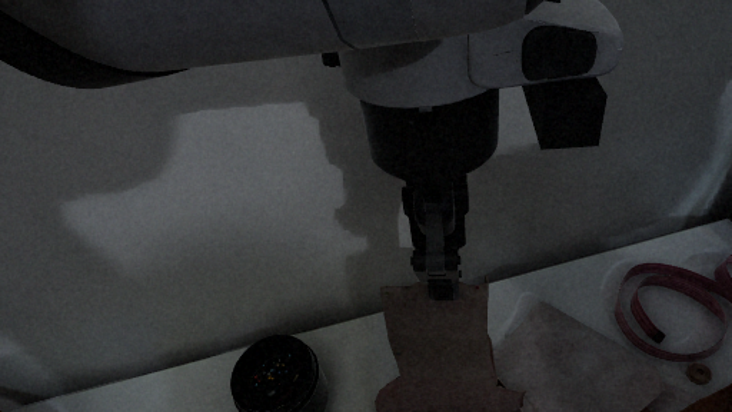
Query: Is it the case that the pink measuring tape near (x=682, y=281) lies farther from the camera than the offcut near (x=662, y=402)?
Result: Yes
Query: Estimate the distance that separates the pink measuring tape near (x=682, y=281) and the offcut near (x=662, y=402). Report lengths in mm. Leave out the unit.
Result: 145
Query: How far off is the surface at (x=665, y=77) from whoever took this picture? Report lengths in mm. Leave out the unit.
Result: 422
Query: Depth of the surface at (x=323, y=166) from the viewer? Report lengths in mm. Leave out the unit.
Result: 413
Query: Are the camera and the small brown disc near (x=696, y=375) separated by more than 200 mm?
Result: Yes
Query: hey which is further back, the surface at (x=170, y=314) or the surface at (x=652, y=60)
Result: surface at (x=170, y=314)
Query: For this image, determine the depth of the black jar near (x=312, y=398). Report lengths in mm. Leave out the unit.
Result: 461
